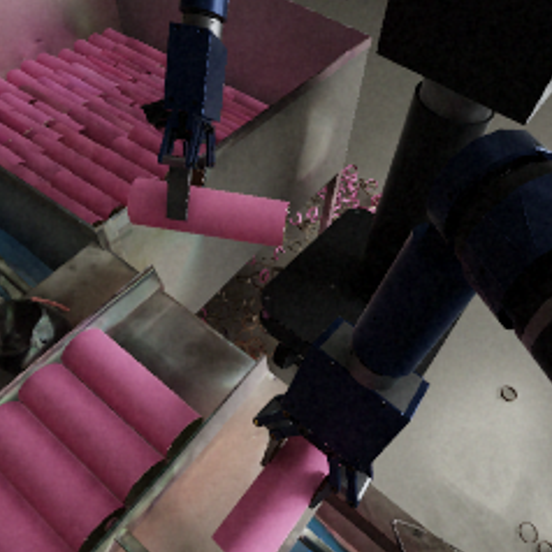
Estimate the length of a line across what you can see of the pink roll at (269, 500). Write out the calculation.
Actual span ≈ 5.0 cm
Opposite edges: (250, 486), (296, 521)
Span in pixels = sqrt((296 - 250)^2 + (521 - 486)^2) = 58 px
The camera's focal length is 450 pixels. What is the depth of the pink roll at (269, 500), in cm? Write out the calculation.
Depth = focal length * actual span / span in pixels = 450 * 5.0 / 58 = 38.8 cm
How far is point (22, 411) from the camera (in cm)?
47.5
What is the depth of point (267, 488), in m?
0.393
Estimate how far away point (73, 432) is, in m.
0.456
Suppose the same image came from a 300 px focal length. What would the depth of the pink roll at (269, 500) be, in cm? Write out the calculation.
Depth = focal length * actual span / span in pixels = 300 * 5.0 / 58 = 25.9 cm
